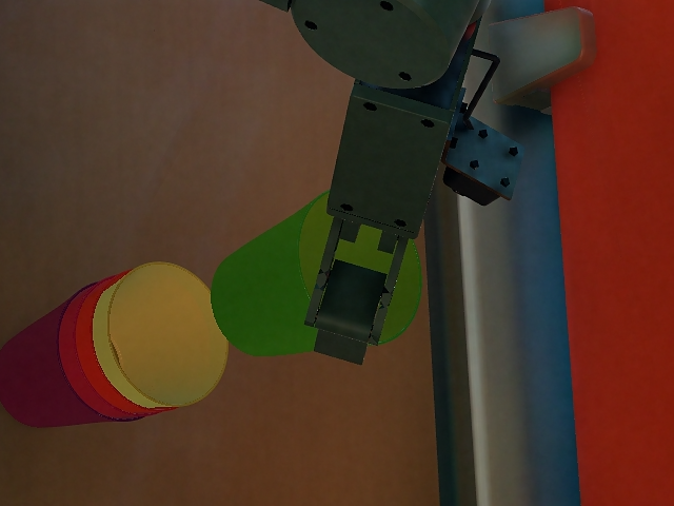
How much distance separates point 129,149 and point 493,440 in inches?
11.85

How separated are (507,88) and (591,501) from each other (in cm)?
27.8

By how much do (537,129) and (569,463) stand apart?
0.737ft

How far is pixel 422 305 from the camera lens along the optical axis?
151.4 cm

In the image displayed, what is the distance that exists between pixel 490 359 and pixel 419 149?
1.960 ft

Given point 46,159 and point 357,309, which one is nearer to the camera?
point 357,309

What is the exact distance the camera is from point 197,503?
1361 millimetres

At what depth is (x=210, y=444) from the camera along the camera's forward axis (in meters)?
1.38

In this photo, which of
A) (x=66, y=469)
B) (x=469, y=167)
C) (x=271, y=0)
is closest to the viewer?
(x=271, y=0)

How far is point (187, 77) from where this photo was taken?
1432mm

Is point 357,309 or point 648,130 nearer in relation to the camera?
point 357,309

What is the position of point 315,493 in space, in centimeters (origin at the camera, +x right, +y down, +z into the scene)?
(-1.3, 14.6, 141.9)

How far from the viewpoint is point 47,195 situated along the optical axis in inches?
52.91

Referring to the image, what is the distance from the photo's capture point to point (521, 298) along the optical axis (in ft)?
4.94

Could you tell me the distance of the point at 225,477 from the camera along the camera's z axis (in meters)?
1.38

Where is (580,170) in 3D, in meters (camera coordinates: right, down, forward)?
(0.156, -0.053, 1.495)

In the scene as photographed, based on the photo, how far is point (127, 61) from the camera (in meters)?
1.41
